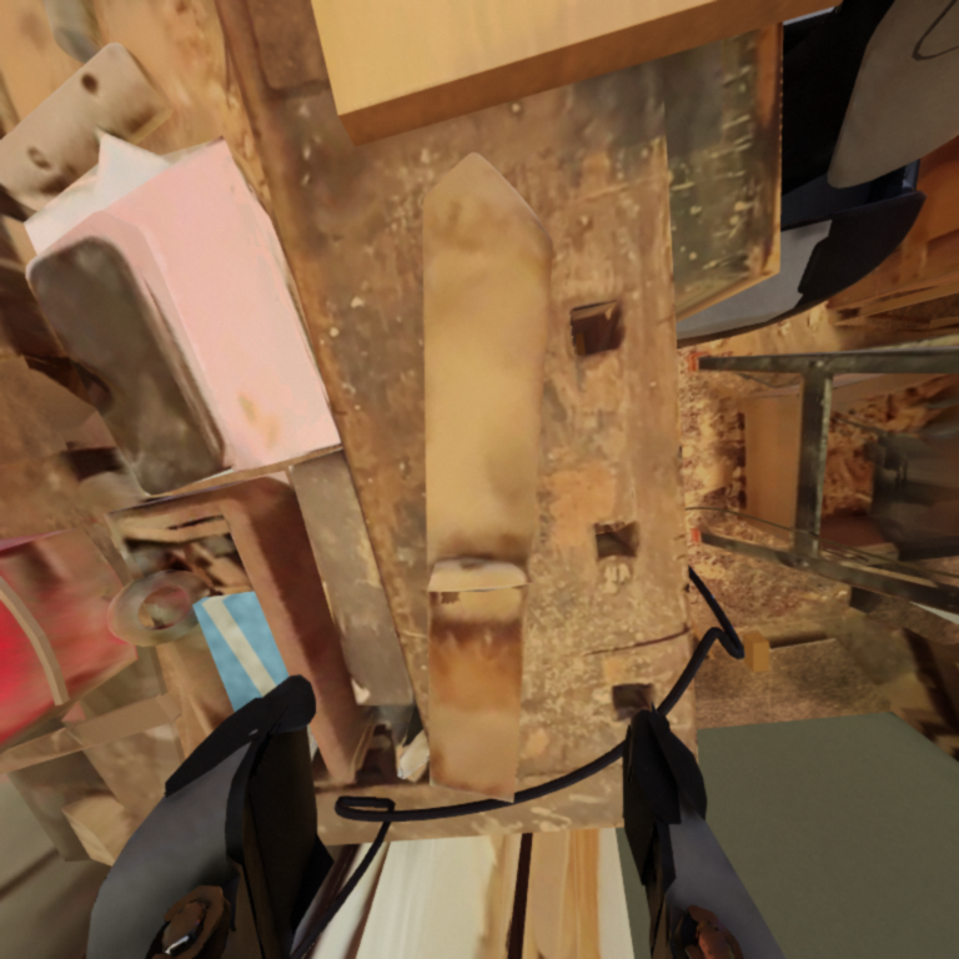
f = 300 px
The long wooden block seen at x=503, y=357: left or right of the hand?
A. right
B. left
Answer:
A.
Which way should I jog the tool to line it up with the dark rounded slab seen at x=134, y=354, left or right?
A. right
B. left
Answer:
B.
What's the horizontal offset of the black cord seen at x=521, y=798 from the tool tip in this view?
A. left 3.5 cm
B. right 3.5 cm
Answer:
B.
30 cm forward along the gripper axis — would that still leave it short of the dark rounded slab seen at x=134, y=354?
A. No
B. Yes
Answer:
A.
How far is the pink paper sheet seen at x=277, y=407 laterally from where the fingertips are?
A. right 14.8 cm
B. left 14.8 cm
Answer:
B.
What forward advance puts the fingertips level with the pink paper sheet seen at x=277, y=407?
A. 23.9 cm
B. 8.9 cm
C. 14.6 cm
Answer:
C.
